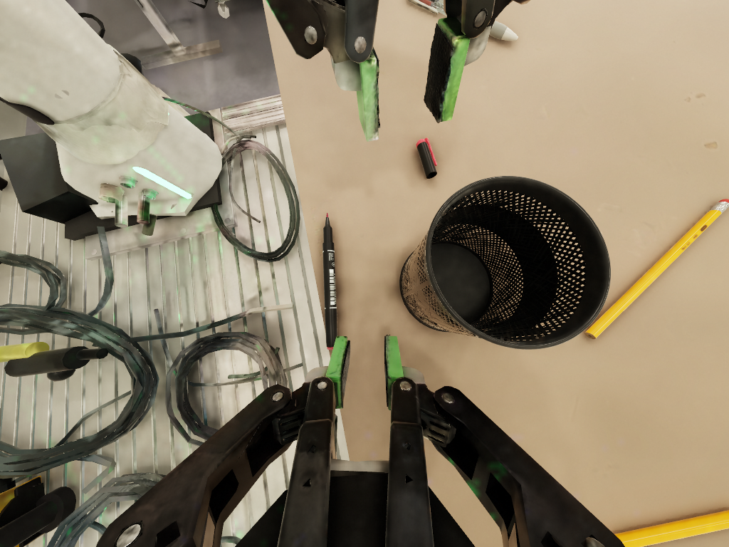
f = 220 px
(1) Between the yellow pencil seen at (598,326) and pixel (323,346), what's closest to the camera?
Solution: yellow pencil seen at (598,326)
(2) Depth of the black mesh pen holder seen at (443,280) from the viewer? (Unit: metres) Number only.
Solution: 0.194
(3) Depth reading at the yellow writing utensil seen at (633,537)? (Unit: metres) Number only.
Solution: 0.152
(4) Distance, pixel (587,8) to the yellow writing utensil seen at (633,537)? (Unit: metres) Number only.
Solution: 0.507
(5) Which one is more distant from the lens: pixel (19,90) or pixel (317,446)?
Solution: pixel (19,90)
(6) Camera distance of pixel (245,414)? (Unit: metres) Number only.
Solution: 0.090
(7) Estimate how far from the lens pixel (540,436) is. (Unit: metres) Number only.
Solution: 0.171
